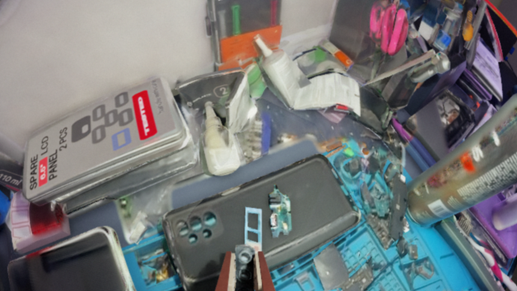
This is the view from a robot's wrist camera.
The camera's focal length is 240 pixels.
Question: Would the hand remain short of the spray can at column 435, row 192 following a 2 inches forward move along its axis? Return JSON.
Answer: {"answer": false}

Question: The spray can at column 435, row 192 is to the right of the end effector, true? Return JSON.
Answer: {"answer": true}

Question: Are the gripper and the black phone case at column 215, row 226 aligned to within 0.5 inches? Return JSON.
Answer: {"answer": false}

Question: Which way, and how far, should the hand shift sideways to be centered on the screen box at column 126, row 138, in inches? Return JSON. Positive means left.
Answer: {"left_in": 4.3}

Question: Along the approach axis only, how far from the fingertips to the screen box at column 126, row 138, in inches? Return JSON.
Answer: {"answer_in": 2.2}

